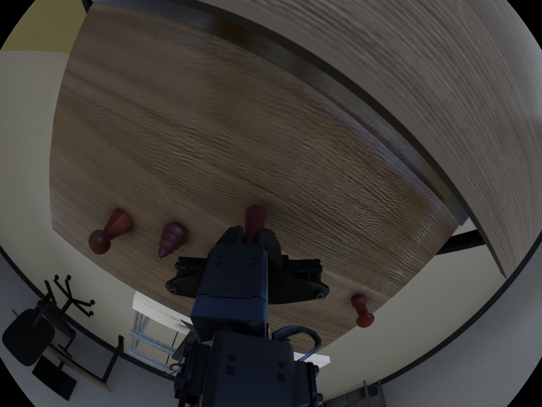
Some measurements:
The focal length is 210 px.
Q1. In three-dimensional space, how far apart are the spot at pixel (218, 64) and the maroon tree-shaped cone at (176, 232)? Measure in centimetres. Roughly is fine. Number only.
A1. 19

Q2. Note to self: check how much farther the red knob-headed peg at (360, 321) is from the camera than the red pawn at (98, 238). Measure in centimetres. Roughly is fine. Number only.
A2. 6

Q3. How much distance separates the camera from the spot at pixel (390, 272)? Measure in centimetres. Roughly is fine. Number only.
A3. 28

